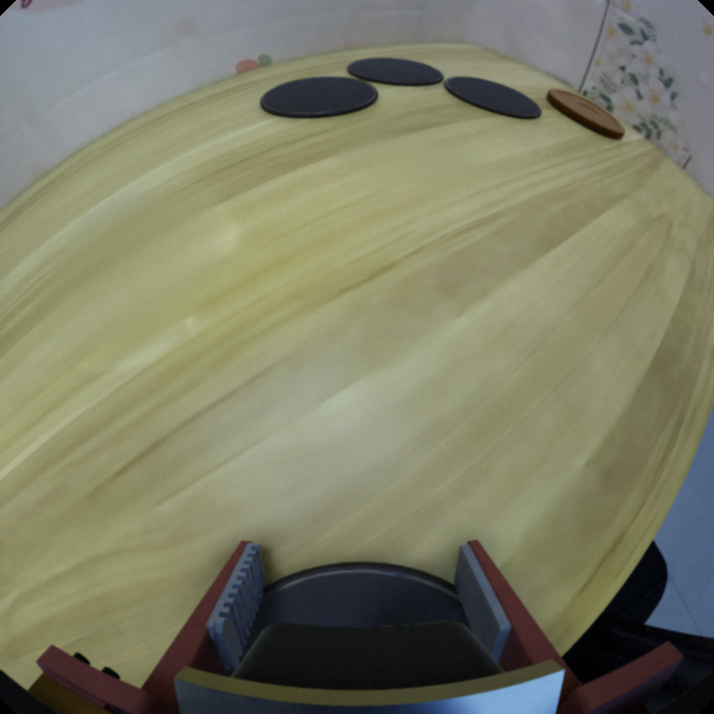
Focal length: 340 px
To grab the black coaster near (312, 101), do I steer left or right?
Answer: left
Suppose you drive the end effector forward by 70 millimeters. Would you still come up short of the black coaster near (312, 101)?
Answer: Yes
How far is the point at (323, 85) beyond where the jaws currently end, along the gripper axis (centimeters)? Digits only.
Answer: 17.8
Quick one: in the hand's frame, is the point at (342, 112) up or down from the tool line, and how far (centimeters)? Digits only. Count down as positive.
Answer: -26.4
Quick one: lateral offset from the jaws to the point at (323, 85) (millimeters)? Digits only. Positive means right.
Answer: -34
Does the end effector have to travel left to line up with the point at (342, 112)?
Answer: Yes
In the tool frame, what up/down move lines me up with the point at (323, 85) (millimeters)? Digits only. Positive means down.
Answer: -325
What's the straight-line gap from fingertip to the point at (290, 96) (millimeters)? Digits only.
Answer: 350
